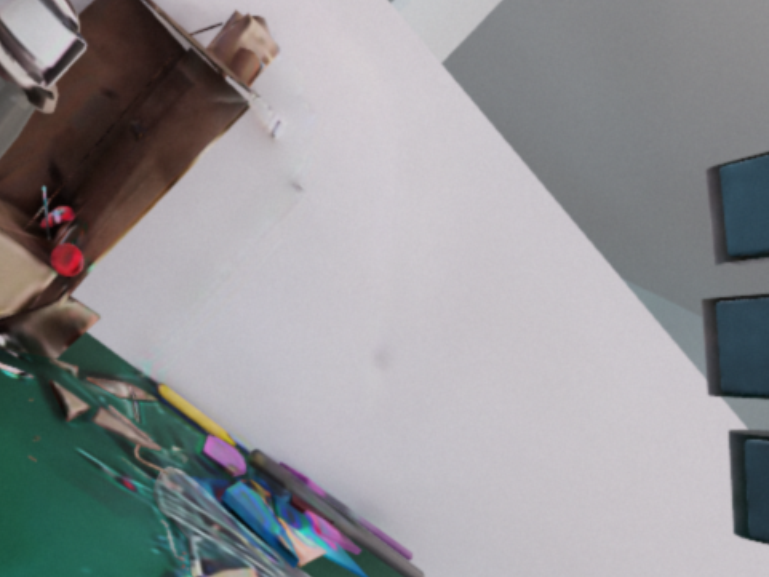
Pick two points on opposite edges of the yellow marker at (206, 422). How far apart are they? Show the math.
Actual size ≈ 10.8 cm
Edge pixels: (156, 385), (234, 444)
Size in the image = √((234 - 156)² + (444 - 385)²) = 98 px
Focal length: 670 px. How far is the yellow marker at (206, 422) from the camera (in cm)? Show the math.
Depth = focal length × actual size / size in the image = 670 × 10.8 / 98 = 73.8 cm
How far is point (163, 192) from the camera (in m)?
0.530
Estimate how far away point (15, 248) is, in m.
0.495
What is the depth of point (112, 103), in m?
0.578
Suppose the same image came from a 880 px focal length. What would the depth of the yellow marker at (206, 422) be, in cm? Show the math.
Depth = focal length × actual size / size in the image = 880 × 10.8 / 98 = 97.0 cm
